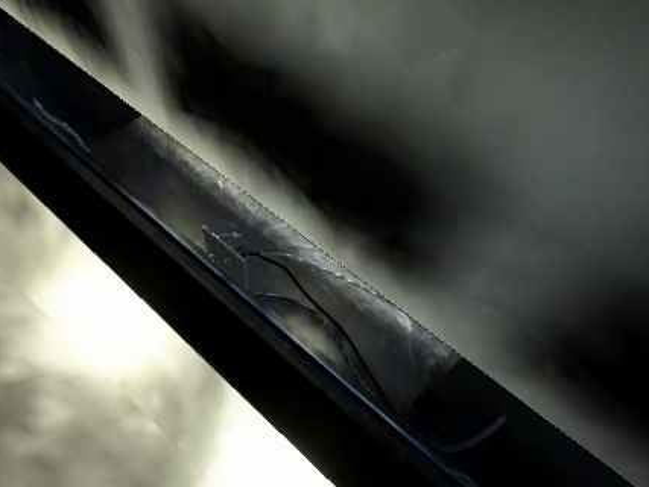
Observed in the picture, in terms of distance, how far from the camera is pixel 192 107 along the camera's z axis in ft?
1.815

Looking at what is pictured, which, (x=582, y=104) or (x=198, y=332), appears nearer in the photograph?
(x=582, y=104)

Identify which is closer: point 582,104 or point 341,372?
point 582,104

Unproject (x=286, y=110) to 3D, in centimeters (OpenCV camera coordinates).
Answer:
(-3.9, -13.5, 43.3)

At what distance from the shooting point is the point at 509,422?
685mm

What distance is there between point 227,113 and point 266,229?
637mm

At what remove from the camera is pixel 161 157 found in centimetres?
123.6

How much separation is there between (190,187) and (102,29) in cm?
62.1

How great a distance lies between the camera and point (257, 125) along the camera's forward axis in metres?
0.483

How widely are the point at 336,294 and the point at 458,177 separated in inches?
28.60

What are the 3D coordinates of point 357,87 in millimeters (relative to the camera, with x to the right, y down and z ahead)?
(27, -129, 355)

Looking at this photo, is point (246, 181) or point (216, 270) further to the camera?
point (216, 270)

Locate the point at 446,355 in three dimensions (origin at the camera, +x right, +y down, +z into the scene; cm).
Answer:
(27.7, 25.6, 98.9)

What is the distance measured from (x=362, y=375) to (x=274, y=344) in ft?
0.703

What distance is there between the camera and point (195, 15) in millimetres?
435

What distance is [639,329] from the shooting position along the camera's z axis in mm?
325

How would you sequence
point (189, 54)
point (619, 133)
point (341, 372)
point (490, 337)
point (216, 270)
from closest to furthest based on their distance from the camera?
point (619, 133)
point (490, 337)
point (189, 54)
point (341, 372)
point (216, 270)

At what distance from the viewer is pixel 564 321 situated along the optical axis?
36.8 cm

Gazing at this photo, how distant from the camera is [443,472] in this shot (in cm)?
82.4

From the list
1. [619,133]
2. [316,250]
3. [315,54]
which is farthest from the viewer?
[316,250]

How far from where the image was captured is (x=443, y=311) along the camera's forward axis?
471mm

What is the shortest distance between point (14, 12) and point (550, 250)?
95.4 centimetres

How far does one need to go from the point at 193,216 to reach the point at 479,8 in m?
0.979
